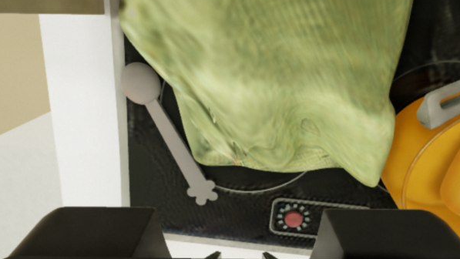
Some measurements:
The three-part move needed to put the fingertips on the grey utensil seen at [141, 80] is 6.0 cm to the left, 8.0 cm up and 5.3 cm forward.
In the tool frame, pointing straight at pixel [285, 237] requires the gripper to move down.
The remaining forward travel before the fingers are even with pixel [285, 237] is 4.8 cm.
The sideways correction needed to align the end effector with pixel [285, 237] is 3.2 cm to the right.
